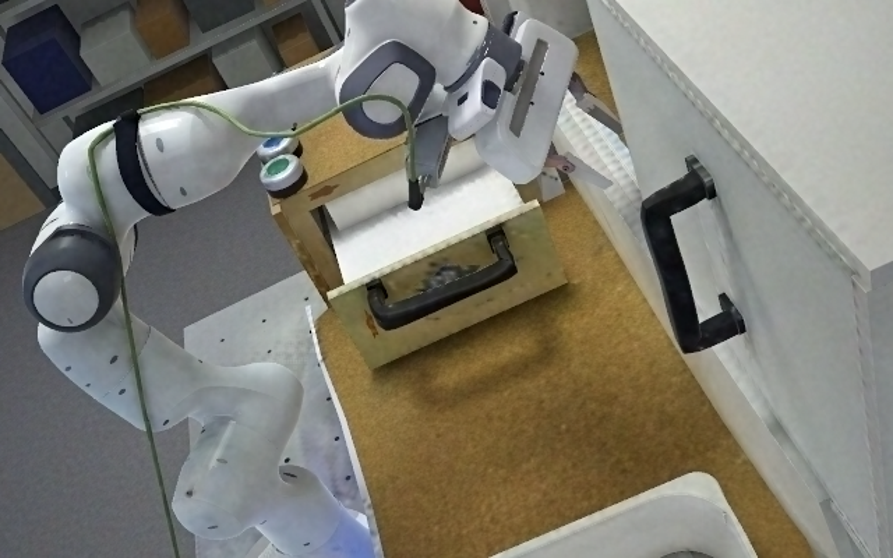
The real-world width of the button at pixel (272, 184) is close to 0.2 feet.
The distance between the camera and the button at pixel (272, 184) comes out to 5.2 feet.
